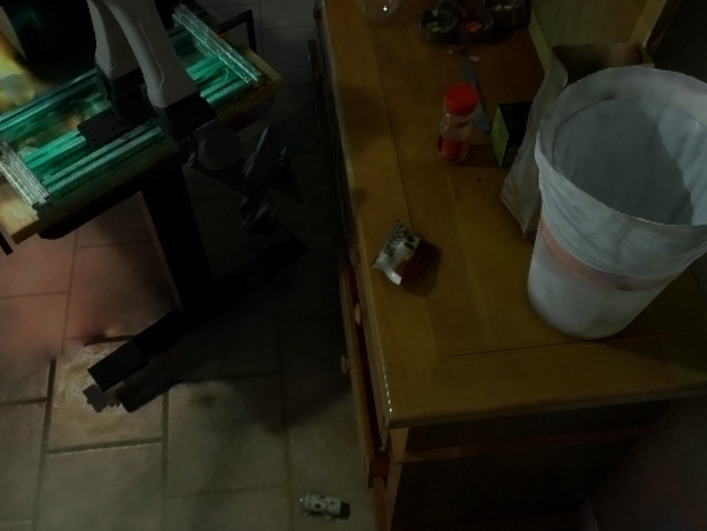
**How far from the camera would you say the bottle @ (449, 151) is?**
~1.25 meters

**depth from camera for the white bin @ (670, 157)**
~0.99 meters

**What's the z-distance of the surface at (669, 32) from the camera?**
~1.20 meters

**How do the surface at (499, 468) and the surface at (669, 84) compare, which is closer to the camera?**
The surface at (669, 84)

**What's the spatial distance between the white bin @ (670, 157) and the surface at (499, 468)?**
~0.69 meters

